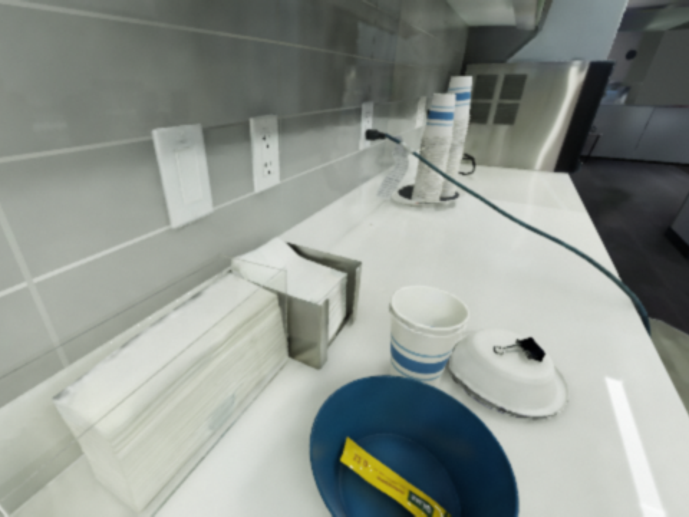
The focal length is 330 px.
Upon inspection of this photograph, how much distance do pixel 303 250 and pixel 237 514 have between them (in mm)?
371

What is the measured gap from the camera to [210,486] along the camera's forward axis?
0.318 metres

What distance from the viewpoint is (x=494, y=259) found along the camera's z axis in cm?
82.3

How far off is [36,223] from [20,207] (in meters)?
0.017

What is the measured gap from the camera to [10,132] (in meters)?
0.223

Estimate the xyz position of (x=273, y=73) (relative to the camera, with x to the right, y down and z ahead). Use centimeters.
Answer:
(-11.2, -28.2, 49.4)

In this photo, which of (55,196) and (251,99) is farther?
(251,99)

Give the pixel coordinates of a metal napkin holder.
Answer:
(315, 323)

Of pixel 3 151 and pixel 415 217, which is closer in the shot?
pixel 3 151

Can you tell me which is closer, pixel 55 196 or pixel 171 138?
pixel 55 196

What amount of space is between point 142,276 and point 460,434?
387 millimetres

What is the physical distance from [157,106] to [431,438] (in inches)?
18.29

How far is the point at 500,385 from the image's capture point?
0.441 m

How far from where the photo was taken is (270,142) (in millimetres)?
519

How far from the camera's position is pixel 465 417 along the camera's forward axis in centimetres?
35.5

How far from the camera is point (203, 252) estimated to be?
1.454 ft

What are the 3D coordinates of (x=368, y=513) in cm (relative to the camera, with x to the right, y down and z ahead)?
(1.9, 23.7, 31.4)

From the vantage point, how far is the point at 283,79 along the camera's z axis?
0.520m

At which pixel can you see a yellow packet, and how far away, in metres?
(411, 494), 0.324 metres

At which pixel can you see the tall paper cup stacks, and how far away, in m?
(435, 137), 1.019 m
